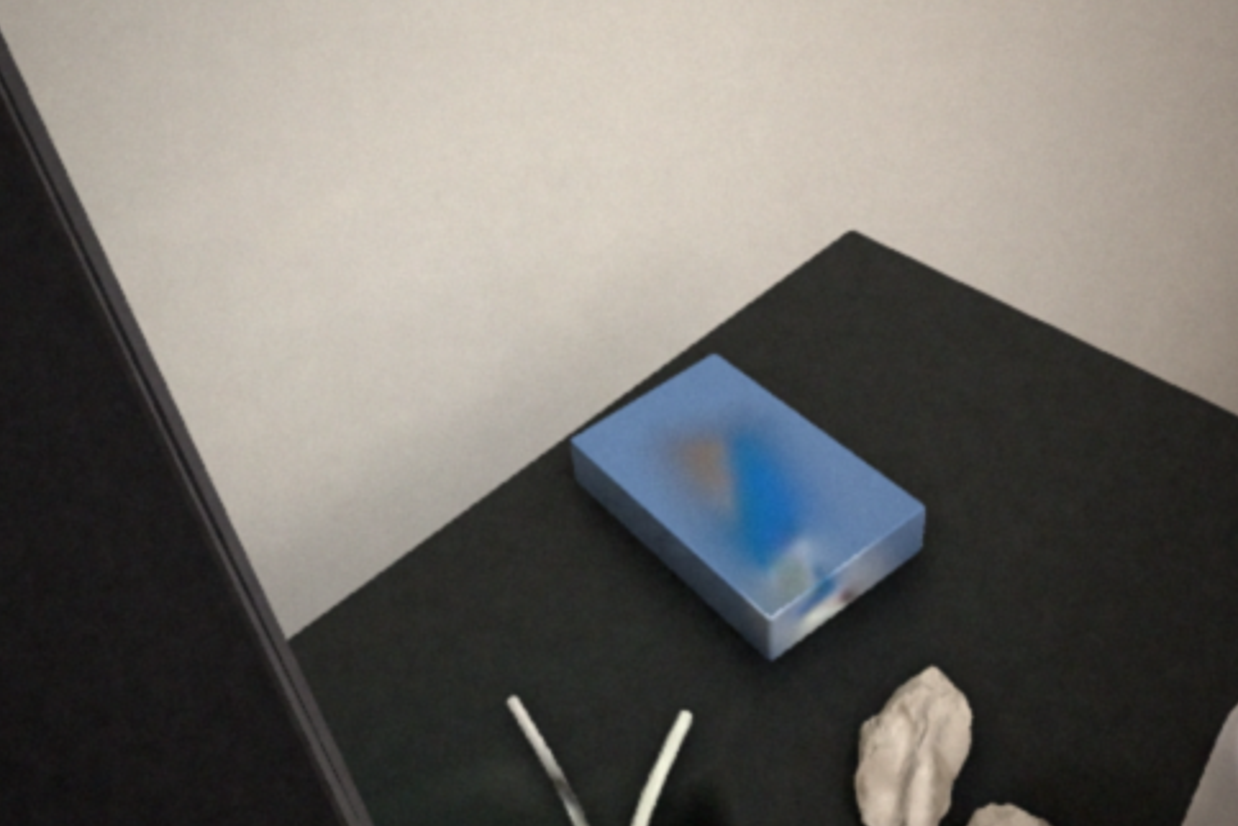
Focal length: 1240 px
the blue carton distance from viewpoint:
0.46 m
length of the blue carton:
0.12 m
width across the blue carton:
0.08 m
